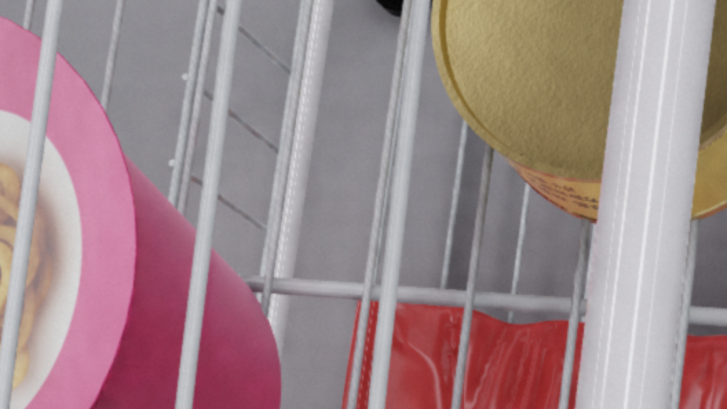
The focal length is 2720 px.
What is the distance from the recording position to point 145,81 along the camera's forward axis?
1.007 m

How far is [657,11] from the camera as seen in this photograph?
11.92 inches

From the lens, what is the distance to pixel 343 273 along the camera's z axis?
960mm

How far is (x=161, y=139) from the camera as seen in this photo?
3.274ft

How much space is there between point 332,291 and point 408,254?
1.152ft

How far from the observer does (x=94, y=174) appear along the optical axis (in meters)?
0.500

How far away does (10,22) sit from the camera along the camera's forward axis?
51.5cm

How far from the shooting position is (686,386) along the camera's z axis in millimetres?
805

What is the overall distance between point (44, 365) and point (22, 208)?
0.168 metres

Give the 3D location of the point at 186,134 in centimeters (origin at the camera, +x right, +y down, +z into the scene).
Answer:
(-5.2, -2.1, 79.9)

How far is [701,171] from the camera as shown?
555 mm

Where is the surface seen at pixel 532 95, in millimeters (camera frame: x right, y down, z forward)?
(35, -22, 560)

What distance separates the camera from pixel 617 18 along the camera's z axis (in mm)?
558

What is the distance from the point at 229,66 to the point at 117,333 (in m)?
0.173

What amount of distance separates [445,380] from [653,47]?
0.538 m

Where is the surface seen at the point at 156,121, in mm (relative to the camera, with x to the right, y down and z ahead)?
(-76, -30, 1001)
